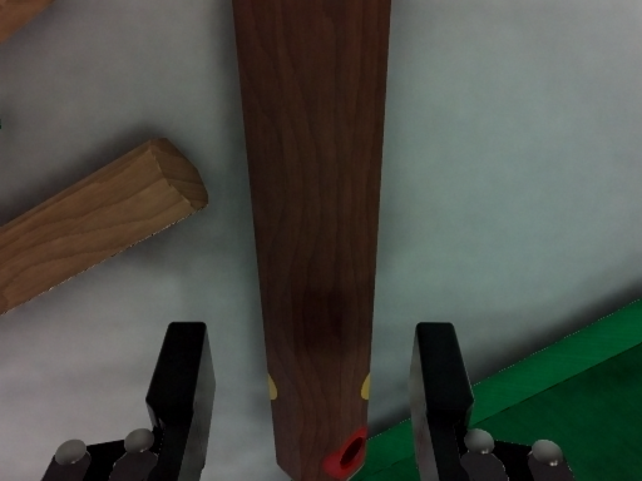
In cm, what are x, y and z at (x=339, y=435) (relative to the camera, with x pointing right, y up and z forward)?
(0.4, -4.7, 14.2)

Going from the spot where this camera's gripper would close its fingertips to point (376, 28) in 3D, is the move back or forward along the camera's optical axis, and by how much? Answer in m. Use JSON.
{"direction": "back", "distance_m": 0.025}

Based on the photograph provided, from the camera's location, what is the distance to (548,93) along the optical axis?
0.116 meters

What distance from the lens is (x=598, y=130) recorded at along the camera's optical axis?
12.1 cm

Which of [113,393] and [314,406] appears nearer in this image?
[314,406]

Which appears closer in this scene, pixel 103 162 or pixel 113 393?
pixel 103 162

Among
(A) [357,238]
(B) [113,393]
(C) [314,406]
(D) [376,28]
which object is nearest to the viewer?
(D) [376,28]

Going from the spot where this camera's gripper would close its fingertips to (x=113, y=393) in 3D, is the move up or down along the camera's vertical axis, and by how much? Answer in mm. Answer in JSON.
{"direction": "down", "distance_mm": 21}

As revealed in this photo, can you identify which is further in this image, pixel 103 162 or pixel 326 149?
pixel 103 162

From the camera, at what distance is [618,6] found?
0.106m

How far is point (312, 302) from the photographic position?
0.116m

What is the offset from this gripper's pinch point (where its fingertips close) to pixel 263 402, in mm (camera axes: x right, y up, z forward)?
(-15, -24, 59)

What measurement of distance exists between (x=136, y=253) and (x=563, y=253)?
0.332ft

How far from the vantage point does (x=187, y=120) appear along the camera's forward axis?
0.120 meters

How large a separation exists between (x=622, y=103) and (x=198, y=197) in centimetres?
8.7

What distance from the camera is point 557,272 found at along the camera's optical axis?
144 mm

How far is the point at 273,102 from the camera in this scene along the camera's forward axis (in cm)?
9.3

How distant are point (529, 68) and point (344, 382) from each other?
2.98 inches

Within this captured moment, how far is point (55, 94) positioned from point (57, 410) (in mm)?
102

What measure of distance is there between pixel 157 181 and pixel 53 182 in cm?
3.3

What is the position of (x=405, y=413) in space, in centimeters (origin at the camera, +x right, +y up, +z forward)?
(2.5, -5.2, 17.6)

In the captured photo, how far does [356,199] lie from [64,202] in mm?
58

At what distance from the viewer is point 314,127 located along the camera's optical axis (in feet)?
0.308

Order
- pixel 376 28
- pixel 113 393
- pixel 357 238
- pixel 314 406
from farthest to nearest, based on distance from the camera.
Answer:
pixel 113 393, pixel 314 406, pixel 357 238, pixel 376 28

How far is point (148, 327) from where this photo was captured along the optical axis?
0.508 feet

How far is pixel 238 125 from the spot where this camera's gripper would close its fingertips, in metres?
0.050

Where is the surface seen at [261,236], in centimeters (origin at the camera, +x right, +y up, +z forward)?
(-1.1, 0.1, 11.4)
